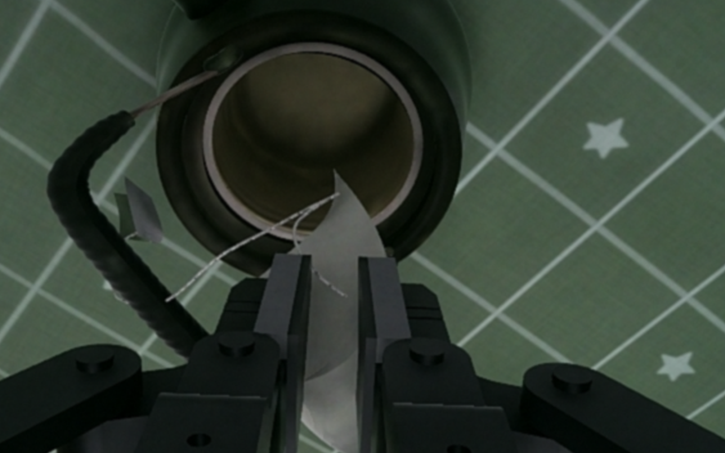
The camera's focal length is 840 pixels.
how far between the black kettle @ (426,34) and the spot at pixel (583,313)
About 5.7 inches.
I need to know which is nearer the camera, the black kettle @ (426,34) or the spot at pixel (625,50).
The black kettle @ (426,34).
How far does the spot at pixel (106,250) sit from the spot at pixel (625,50)?
About 6.6 inches.
How far off is the spot at pixel (67,35) from whoever took this picture?
About 10.0 inches.
